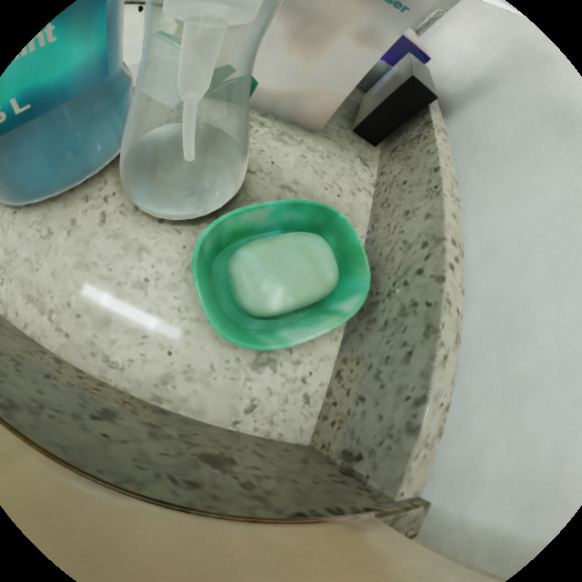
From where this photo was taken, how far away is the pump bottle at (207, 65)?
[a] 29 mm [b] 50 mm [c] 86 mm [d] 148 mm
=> [b] 50 mm
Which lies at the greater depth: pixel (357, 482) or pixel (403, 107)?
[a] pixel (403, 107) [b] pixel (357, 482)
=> [a] pixel (403, 107)
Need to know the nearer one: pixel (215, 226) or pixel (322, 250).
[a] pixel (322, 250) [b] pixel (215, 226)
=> [b] pixel (215, 226)
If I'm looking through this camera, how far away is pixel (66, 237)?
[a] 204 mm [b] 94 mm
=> [b] 94 mm
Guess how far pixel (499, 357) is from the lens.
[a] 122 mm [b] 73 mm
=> [b] 73 mm
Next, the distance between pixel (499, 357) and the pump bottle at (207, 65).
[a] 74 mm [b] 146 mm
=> [b] 146 mm
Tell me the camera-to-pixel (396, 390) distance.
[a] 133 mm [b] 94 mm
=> [b] 94 mm
